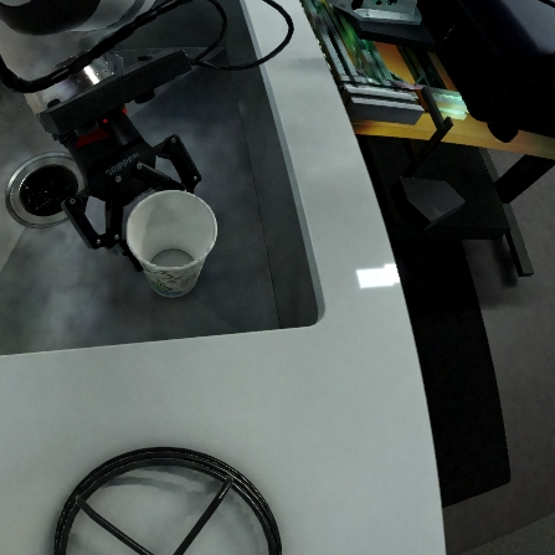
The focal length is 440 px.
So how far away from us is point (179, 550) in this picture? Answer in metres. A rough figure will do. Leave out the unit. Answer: 0.24
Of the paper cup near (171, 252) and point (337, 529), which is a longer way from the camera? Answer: paper cup near (171, 252)
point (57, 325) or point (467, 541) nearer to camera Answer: point (57, 325)
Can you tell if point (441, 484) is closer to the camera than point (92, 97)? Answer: Nope
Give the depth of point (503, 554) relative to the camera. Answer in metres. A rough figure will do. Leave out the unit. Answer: 1.16
